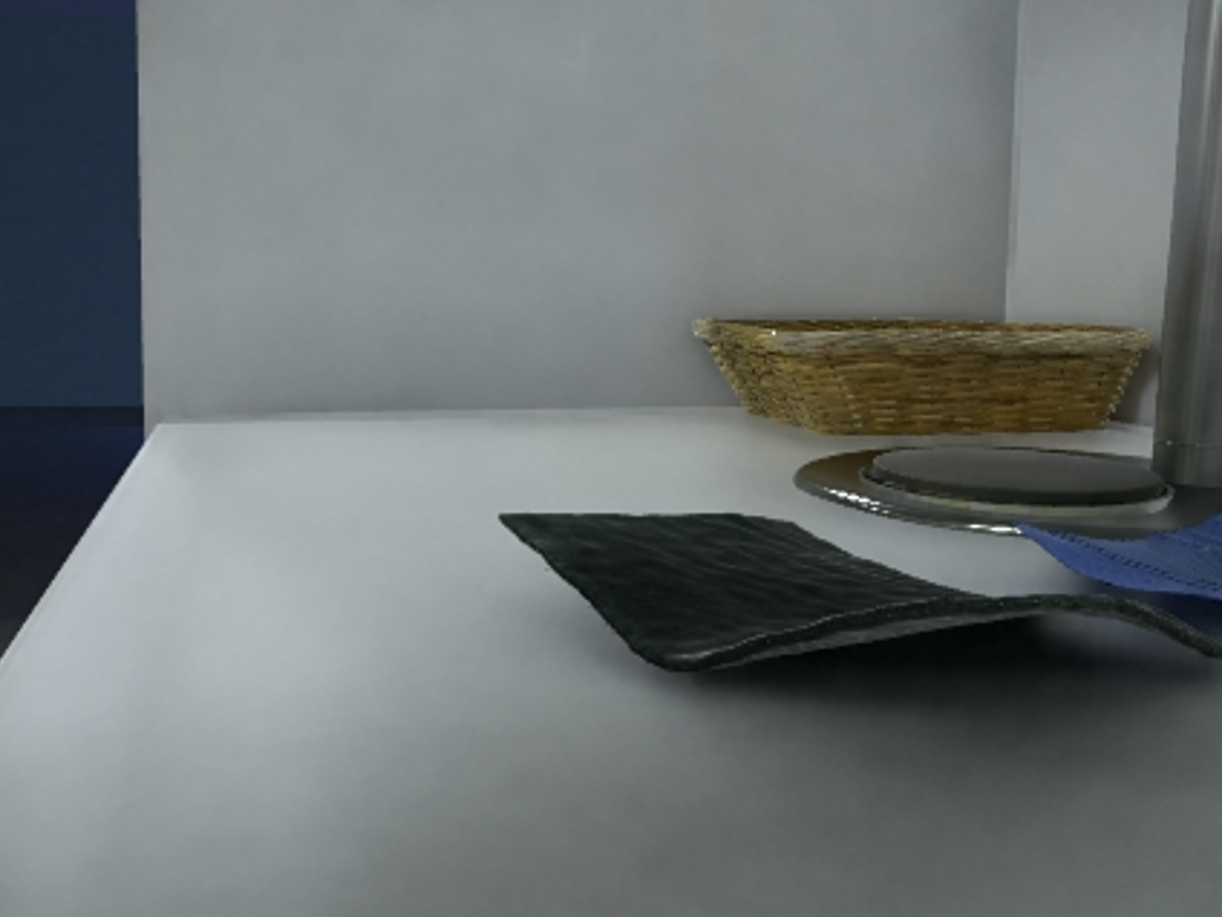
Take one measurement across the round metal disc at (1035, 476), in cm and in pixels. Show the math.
Real span: about 11.3 cm
Edges: (873, 466), (1161, 484)
Span in pixels = sqrt((1161 - 873)^2 + (484 - 466)^2) = 289 px
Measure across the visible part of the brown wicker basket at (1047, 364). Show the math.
Real span: about 23.7 cm
Edges: (726, 377), (1126, 377)
Span in pixels = 1126 - 726 = 400 px
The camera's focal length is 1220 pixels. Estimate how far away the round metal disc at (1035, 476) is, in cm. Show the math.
Depth = focal length * real span / span in pixels = 1220 * 11.3 / 289 = 47.7 cm
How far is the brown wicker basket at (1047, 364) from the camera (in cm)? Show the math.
Depth = focal length * real span / span in pixels = 1220 * 23.7 / 400 = 72.3 cm
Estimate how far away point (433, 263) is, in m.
0.754
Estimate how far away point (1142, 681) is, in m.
0.277
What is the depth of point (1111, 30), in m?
0.768
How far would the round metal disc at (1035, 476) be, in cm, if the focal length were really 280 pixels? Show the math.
Depth = focal length * real span / span in pixels = 280 * 11.3 / 289 = 10.9 cm
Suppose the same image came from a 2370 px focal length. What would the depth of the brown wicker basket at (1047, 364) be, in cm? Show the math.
Depth = focal length * real span / span in pixels = 2370 * 23.7 / 400 = 140.4 cm
